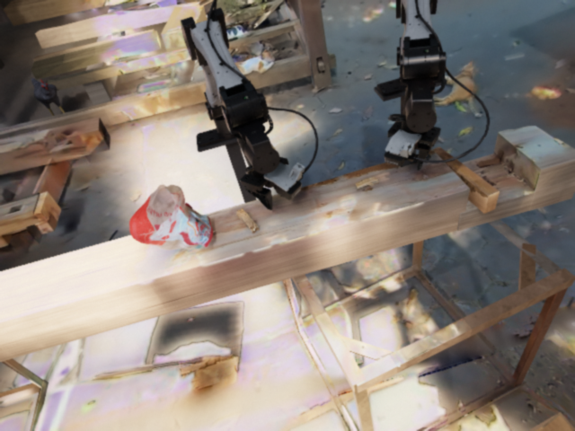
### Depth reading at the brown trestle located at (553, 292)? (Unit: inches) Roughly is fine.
about 35 inches

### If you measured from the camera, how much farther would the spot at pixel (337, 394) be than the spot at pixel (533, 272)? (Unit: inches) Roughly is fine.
about 16 inches

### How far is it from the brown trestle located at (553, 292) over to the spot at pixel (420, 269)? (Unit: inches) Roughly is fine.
about 29 inches

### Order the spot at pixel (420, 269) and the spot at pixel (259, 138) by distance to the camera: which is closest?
the spot at pixel (259, 138)

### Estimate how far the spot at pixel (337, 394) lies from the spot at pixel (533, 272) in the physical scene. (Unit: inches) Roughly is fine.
about 29 inches

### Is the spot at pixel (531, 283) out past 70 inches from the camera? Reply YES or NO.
NO

